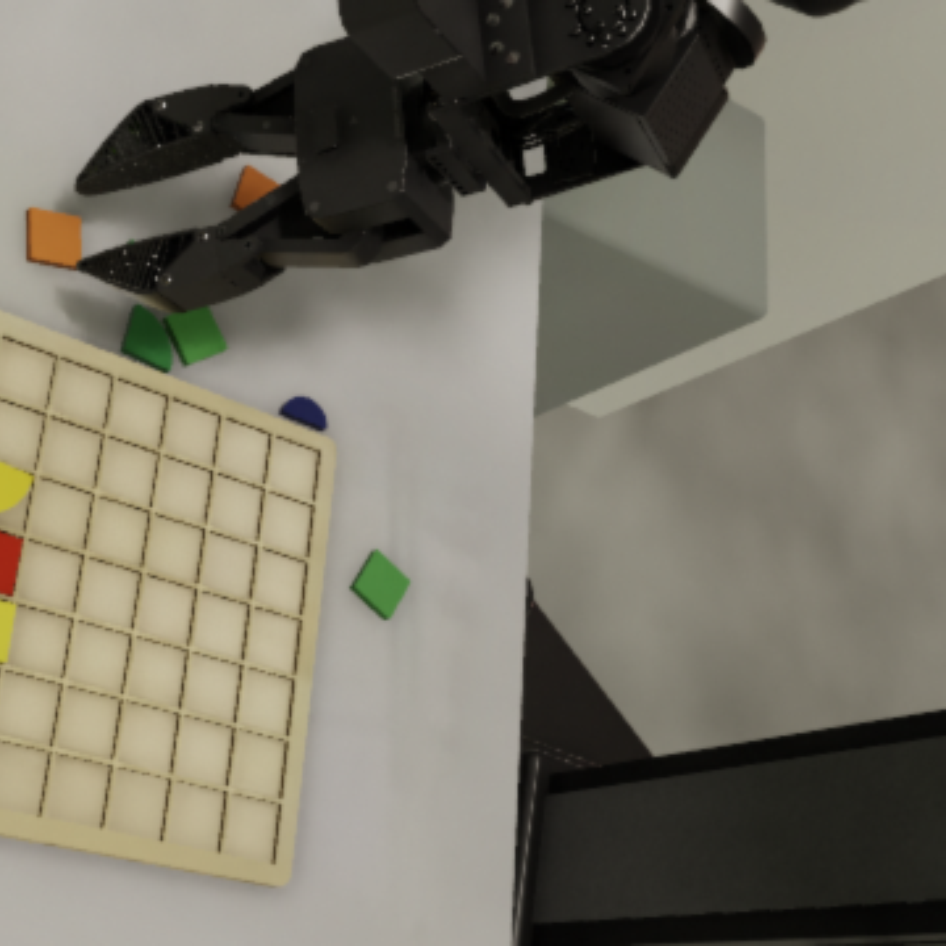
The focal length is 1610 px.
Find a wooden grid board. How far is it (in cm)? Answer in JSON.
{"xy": [116, 723], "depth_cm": 72.0}
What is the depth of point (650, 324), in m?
1.210
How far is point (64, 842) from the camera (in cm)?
68.8
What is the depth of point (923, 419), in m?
2.464
